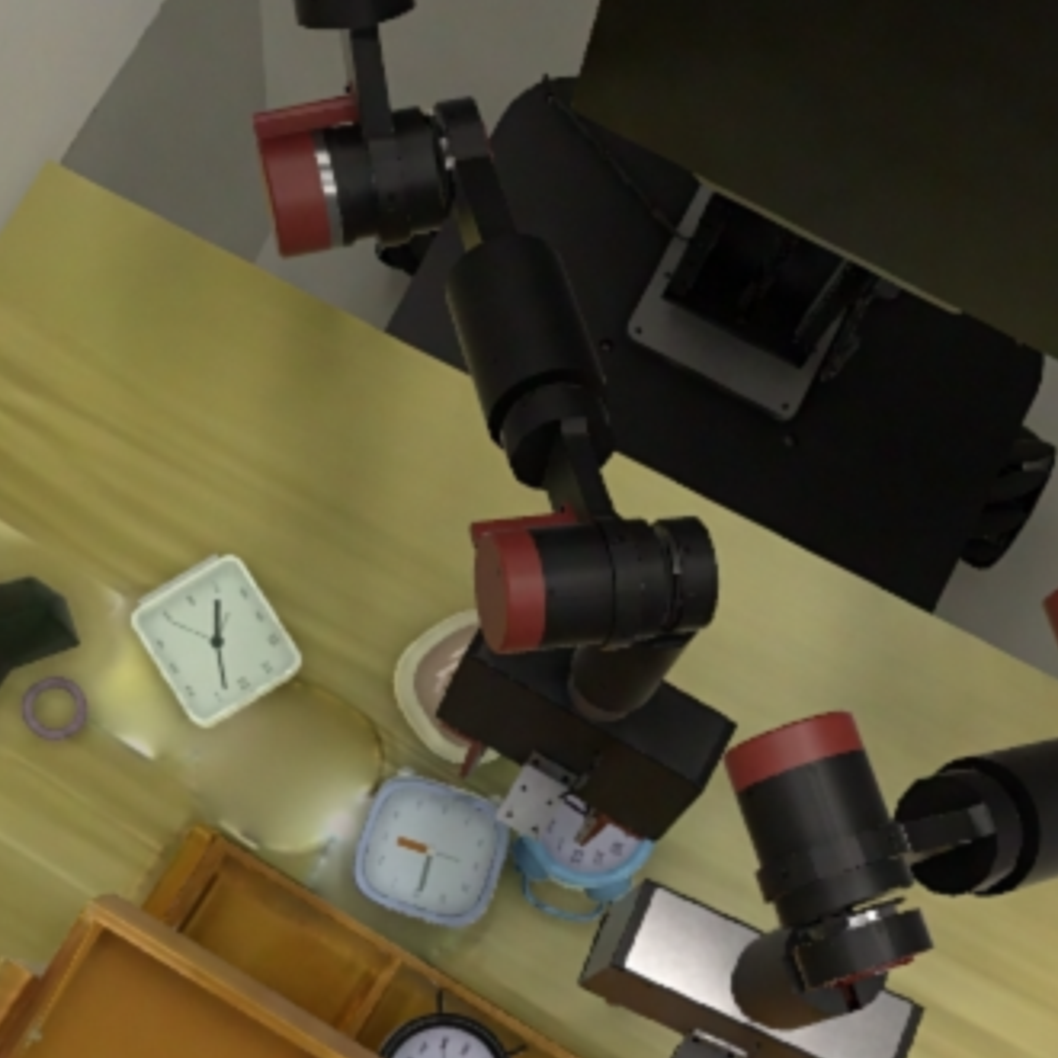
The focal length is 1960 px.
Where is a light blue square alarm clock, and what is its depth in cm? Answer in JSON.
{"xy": [434, 828], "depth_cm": 122.8}
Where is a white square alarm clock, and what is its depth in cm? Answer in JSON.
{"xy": [229, 668], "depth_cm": 123.8}
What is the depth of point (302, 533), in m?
1.28
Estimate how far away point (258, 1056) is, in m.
0.88
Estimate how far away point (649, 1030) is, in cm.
125.0
